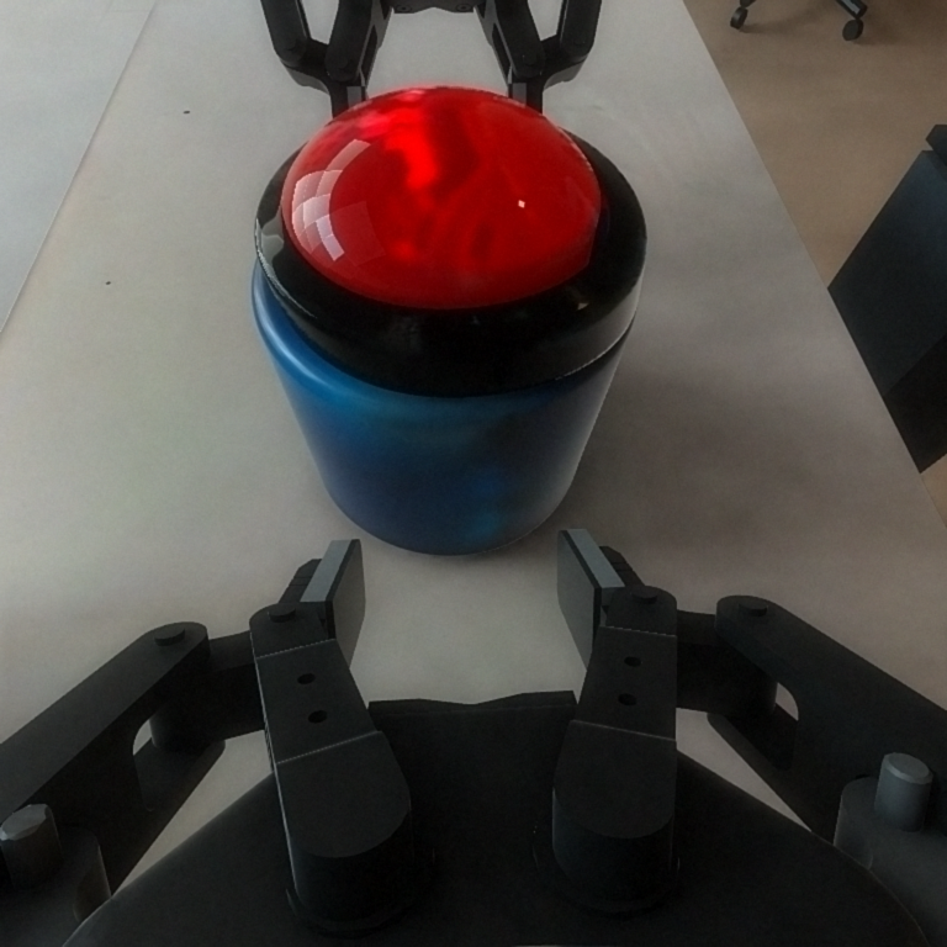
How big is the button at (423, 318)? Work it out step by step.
Physical size ≈ 13.0 cm
Edges: (346, 516), (511, 98)
Size in pixels = √((511 - 346)² + (516 - 98)²) = 449 px
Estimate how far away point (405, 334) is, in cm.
12.7
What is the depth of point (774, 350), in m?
0.265
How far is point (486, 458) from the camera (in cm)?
15.8
